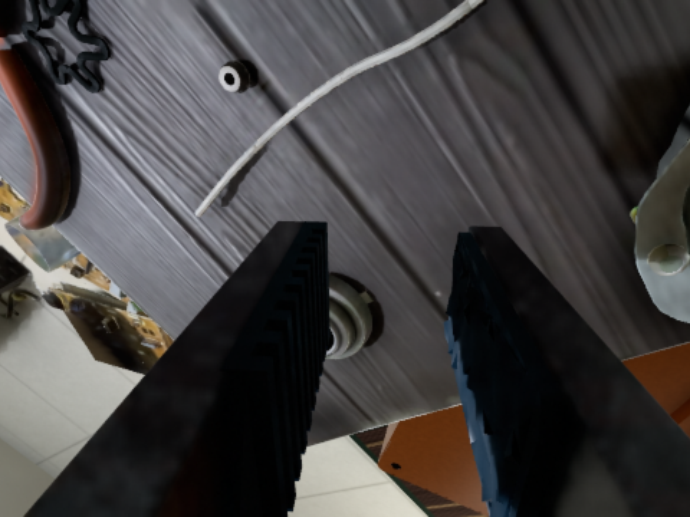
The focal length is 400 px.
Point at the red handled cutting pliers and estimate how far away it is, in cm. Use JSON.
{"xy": [45, 204], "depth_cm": 16.7}
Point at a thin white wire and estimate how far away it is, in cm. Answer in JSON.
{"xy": [354, 72], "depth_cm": 11.1}
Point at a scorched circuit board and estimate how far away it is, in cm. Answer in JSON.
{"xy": [102, 329], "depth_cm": 93.3}
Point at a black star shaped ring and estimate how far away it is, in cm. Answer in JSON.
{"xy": [53, 12], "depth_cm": 12.6}
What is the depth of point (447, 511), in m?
0.963
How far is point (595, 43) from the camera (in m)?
0.095
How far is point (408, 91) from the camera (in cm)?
11.2
